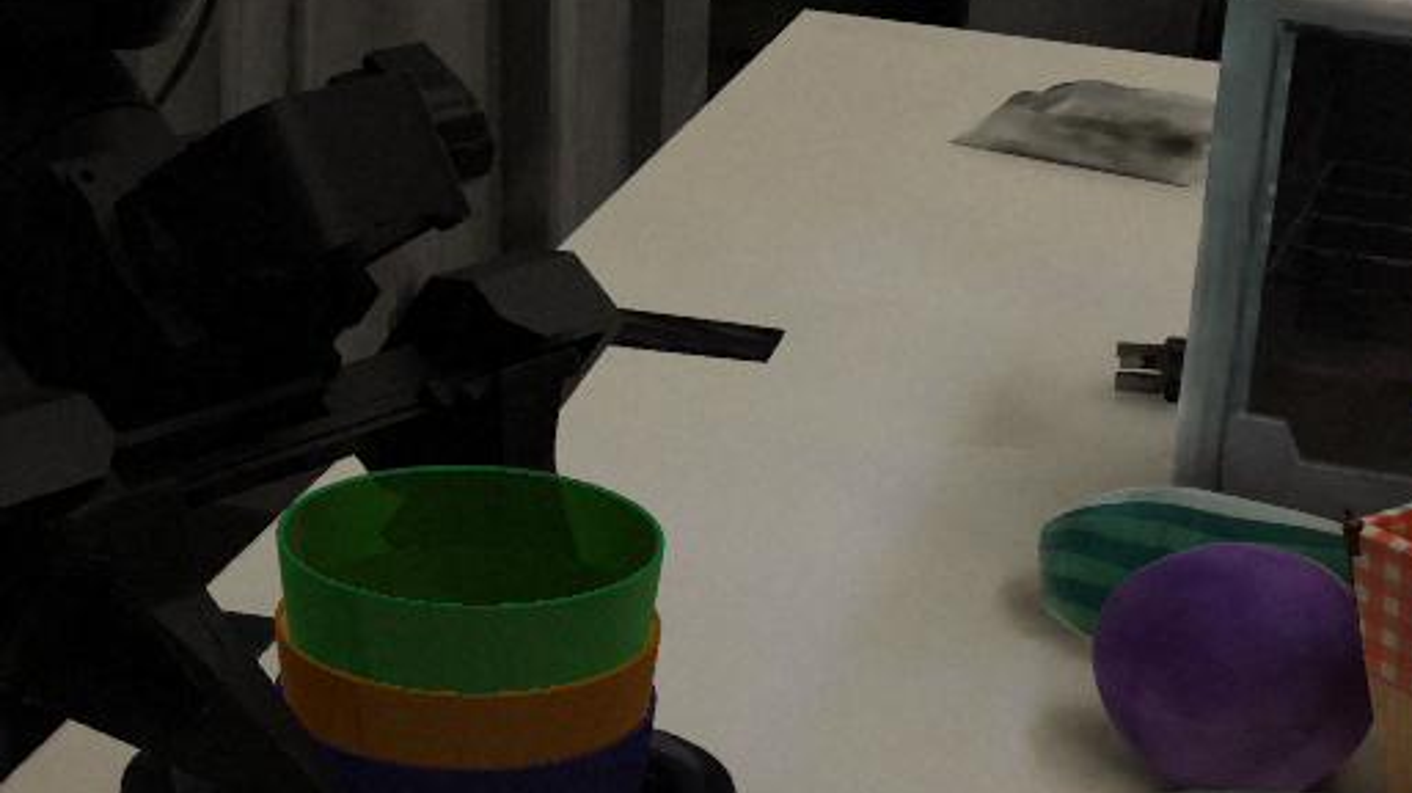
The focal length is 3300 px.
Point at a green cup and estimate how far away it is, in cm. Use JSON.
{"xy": [488, 560], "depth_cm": 70.3}
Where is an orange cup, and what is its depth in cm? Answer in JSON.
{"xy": [359, 709], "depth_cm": 64.1}
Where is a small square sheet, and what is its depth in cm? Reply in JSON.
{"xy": [1121, 125], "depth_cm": 152.3}
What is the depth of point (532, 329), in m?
0.722
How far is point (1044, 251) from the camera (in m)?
1.381
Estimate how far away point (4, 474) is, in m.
0.615
